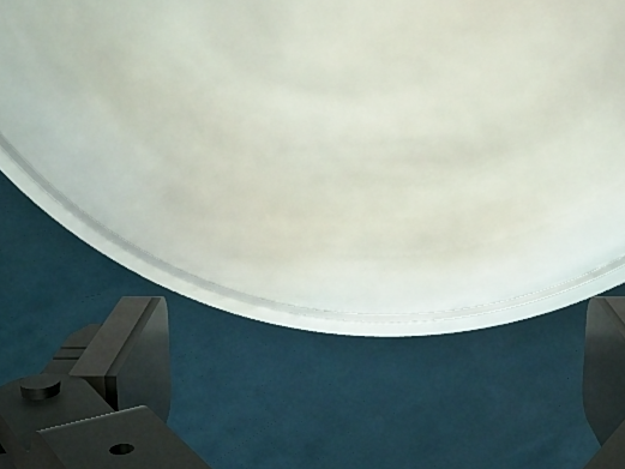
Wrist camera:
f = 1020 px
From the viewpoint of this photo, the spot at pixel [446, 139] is twenty-three centimetres away.
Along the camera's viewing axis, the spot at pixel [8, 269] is twenty-six centimetres out.
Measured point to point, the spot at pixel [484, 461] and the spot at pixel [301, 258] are nine centimetres apart.
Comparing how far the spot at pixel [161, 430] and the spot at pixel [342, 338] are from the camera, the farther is the spot at pixel [342, 338].
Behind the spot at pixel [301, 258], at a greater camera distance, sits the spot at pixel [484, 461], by five centimetres.
